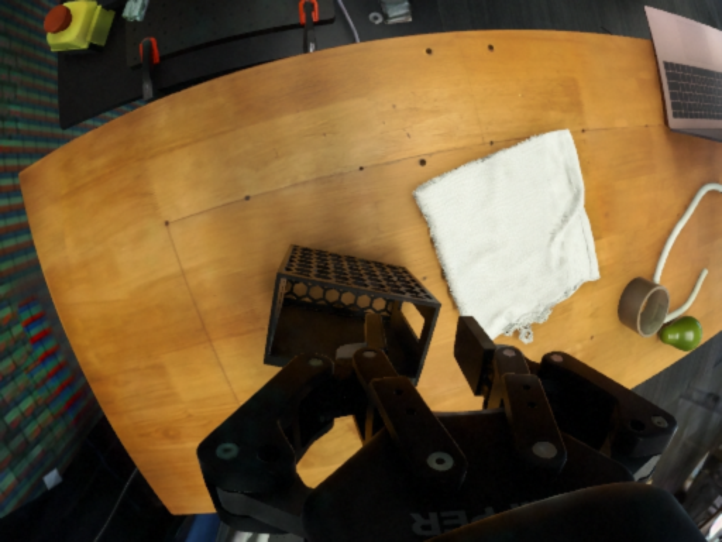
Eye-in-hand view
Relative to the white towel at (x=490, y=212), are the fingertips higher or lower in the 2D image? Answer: Lower
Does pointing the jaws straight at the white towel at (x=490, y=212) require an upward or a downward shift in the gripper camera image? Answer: Up
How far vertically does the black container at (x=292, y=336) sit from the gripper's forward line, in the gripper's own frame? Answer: Down by 7.4 cm
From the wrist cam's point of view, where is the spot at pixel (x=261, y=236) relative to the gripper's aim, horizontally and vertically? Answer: Left by 13.3 cm, up by 0.4 cm
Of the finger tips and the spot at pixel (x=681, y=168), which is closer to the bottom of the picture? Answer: The finger tips
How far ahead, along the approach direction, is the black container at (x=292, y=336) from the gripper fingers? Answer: 14.7 cm
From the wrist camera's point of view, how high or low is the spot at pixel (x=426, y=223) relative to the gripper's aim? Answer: Up by 1.4 cm
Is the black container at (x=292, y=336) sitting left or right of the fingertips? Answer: Left
